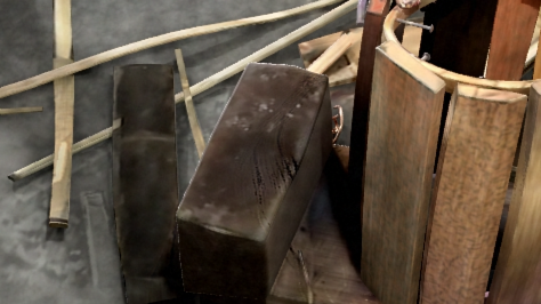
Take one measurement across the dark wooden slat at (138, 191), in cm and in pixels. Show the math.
True size ≈ 4.6 cm
Edge pixels: (113, 193), (179, 189)
Apparent size = √((179 - 113)² + (193 - 189)²) = 66 px
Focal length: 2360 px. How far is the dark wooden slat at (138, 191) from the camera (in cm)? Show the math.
Depth = focal length · true size / apparent size = 2360 · 4.6 / 66 = 164.5 cm
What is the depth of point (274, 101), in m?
1.597
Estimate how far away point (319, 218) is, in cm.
161.8
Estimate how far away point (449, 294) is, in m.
1.518
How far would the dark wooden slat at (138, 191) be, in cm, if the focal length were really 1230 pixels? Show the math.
Depth = focal length · true size / apparent size = 1230 · 4.6 / 66 = 85.7 cm
